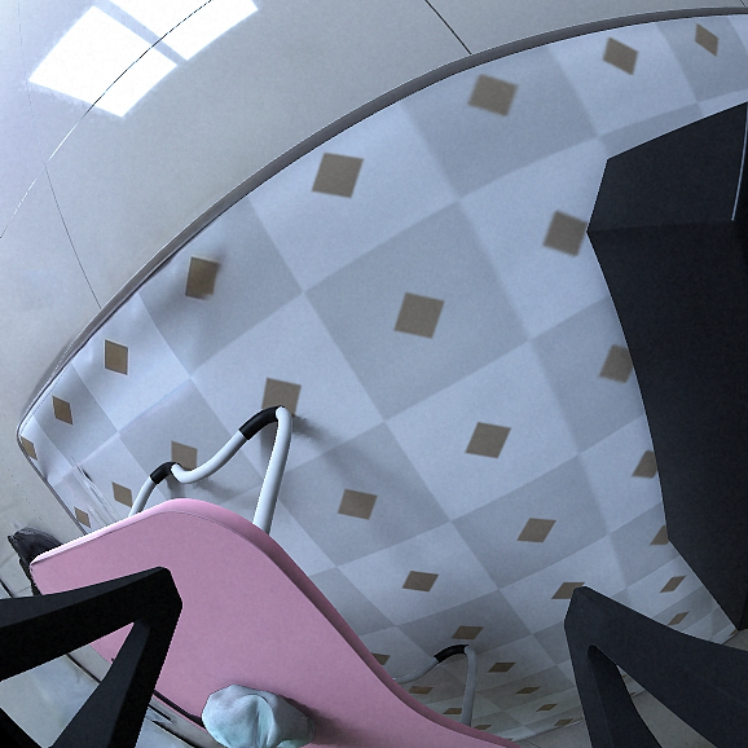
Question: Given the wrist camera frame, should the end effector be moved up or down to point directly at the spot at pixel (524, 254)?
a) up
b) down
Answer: a

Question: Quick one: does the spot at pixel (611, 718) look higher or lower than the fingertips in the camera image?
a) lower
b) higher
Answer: a

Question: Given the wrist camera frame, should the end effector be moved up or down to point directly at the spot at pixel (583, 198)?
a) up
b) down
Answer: a

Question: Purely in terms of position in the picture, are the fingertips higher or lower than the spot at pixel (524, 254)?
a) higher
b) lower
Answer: b

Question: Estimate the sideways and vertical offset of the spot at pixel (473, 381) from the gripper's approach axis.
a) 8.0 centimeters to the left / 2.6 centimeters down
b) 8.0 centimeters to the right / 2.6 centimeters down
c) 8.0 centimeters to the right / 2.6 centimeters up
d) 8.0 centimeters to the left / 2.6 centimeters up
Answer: b

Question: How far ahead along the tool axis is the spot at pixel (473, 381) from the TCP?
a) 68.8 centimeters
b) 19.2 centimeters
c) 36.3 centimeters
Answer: c

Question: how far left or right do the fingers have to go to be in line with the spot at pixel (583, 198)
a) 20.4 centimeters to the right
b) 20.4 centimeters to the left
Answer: a

